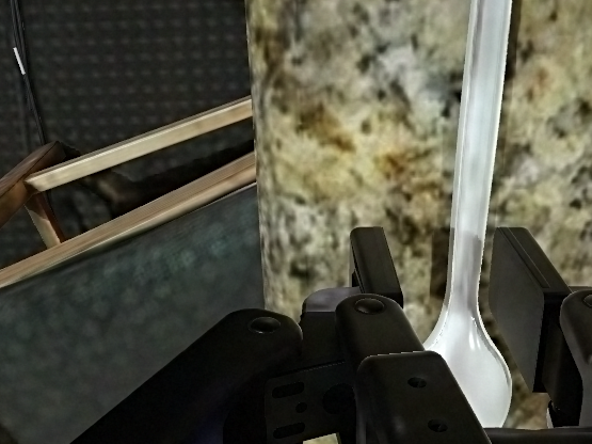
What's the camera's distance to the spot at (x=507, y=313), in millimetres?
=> 154
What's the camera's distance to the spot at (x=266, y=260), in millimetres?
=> 209
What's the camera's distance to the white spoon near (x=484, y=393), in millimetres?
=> 201
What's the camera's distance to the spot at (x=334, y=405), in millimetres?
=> 121
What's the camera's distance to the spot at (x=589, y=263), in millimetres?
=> 199
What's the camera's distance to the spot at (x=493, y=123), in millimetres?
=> 182
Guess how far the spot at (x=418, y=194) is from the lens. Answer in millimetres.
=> 193
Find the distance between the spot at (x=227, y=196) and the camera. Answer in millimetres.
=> 607
